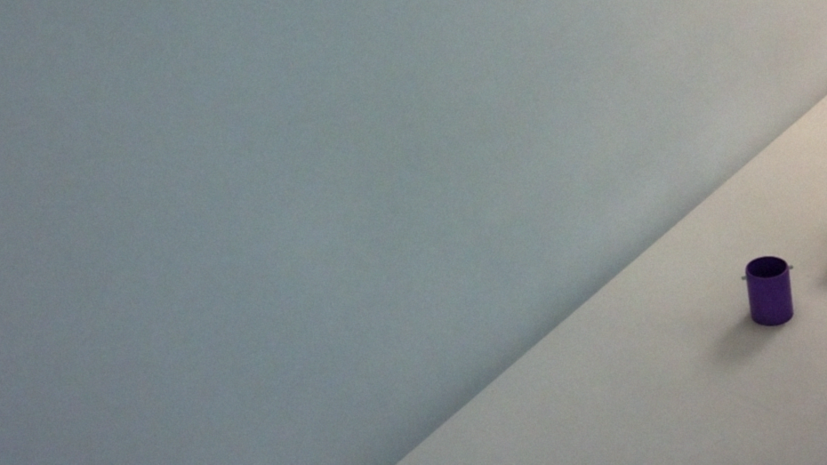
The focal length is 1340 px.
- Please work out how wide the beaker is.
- Approx. 0.05 m
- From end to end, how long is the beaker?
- Approx. 0.08 m
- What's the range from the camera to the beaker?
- Approx. 1.59 m
